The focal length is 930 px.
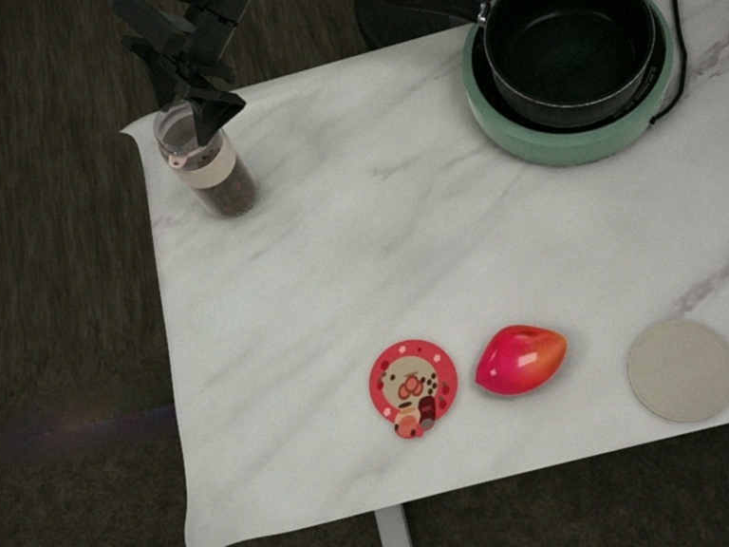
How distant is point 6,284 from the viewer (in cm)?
218.8

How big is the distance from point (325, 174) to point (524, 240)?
29.3cm

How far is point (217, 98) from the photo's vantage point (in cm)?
104.2

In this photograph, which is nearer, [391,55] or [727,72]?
[727,72]

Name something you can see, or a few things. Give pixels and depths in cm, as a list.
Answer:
- clear bottle [232, 179]: 120.5 cm
- black power cord [680, 35]: 123.7 cm
- red round coaster [402, 369]: 115.5 cm

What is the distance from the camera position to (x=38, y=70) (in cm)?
240.4

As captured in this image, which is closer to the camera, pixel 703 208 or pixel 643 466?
pixel 703 208

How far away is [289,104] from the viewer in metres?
1.336

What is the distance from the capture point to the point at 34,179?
89.79 inches

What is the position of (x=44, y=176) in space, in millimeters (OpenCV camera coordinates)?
(-788, -239, 2279)

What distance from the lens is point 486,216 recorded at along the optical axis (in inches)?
47.66

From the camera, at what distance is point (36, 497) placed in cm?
197.9

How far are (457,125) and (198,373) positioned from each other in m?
0.483

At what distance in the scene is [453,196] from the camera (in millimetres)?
1231

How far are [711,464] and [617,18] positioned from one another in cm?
93.3

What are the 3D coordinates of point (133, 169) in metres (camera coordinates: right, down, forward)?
(-0.557, -0.251, 2.232)

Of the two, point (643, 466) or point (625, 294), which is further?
point (643, 466)

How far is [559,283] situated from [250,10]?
1456 millimetres
